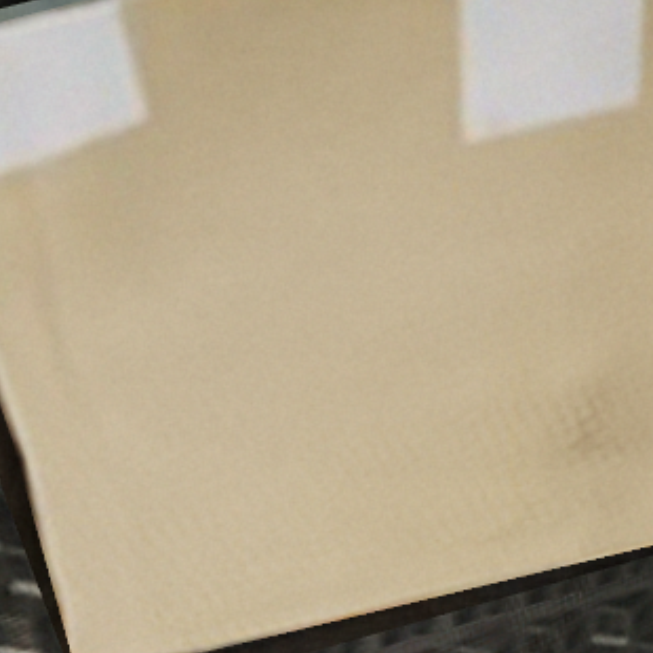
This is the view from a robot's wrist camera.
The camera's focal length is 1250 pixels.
1. For this image, determine the depth of the point at x=590, y=258. Tell me briefly.
About 0.121 meters.
2. For this image, determine the depth of the point at x=599, y=184. Tell me briefly.
About 0.117 meters.
3. For this image, determine the depth of the large beige cardboard sheet at x=319, y=207. Tell me briefly.
About 0.113 meters.
4. For this image, determine the depth of the point at x=38, y=262. Tell me briefly.
About 0.109 meters.
5. For this image, determine the depth of the point at x=348, y=466. Tell me briefly.
About 0.128 meters.
6. For this image, determine the depth of the point at x=453, y=453. Tell me briefly.
About 0.130 meters.
7. Camera distance of the point at x=173, y=540? Tell me briefly.
0.128 meters from the camera.
8. Estimate how far from the lens the point at x=338, y=647 is. Tell me briefly.
0.143 meters or so.
